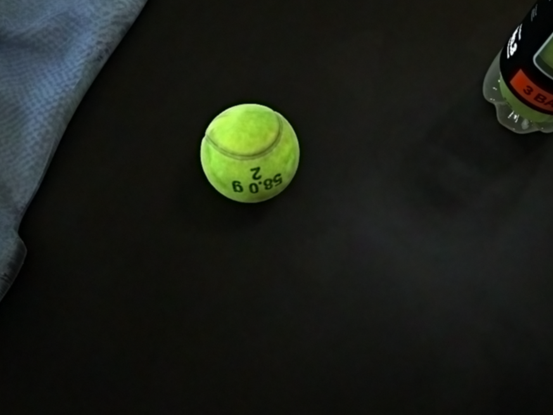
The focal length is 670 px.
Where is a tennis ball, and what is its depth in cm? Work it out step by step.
Location: (254, 168)
Edges: (200, 153), (299, 153)
Span in pixels = 299 - 200 = 99 px
Actual span ~ 6.5 cm
Distance = focal length * actual span / span in pixels = 670 * 6.5 / 99 = 44.0 cm
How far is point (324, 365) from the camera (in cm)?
43.3
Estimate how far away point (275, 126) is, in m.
0.428
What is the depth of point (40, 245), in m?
0.444
